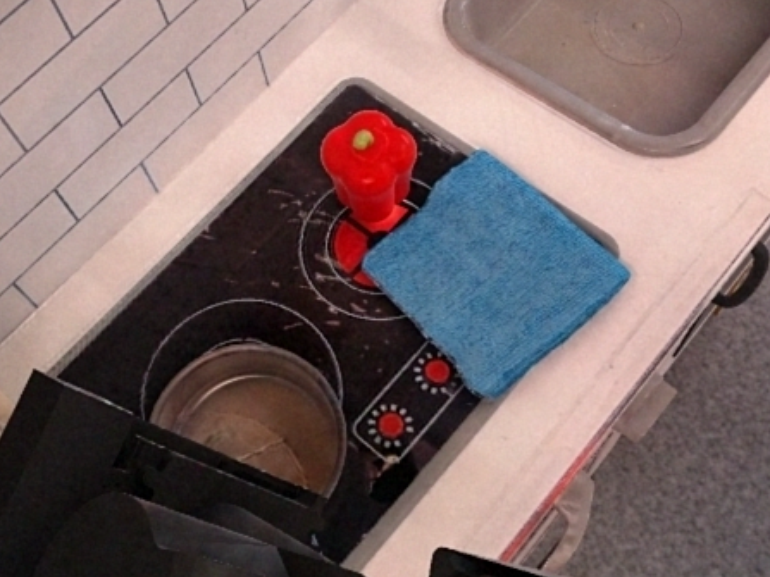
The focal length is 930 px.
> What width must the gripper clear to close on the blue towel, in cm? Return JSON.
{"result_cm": 10.5}
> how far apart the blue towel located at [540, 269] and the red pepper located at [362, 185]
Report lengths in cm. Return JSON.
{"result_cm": 10.5}
